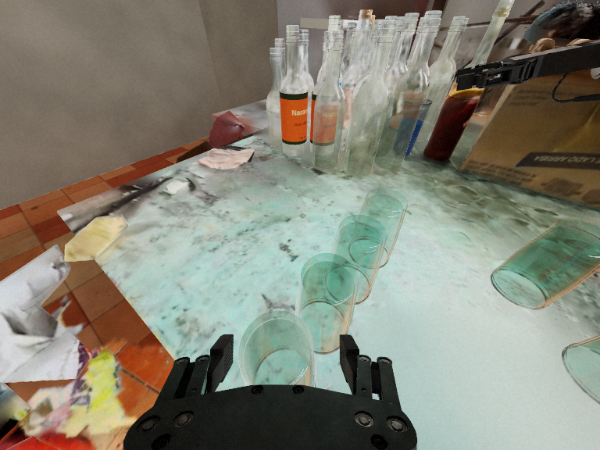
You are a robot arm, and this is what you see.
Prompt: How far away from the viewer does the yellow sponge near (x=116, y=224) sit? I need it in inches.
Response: Approx. 14.3 inches.

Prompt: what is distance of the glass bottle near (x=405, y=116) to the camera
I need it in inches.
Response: Approx. 18.1 inches.

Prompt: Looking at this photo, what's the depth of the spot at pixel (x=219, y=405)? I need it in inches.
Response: Approx. 3.0 inches.

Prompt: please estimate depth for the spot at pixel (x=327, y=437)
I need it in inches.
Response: Approx. 2.5 inches.

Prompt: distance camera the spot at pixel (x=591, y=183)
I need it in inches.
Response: Approx. 16.5 inches.

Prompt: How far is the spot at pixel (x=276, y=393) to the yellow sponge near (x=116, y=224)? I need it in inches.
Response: Approx. 16.6 inches.

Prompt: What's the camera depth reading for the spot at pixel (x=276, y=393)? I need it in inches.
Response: Approx. 3.2 inches.

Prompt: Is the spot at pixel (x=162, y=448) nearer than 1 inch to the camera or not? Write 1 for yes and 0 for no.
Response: 0

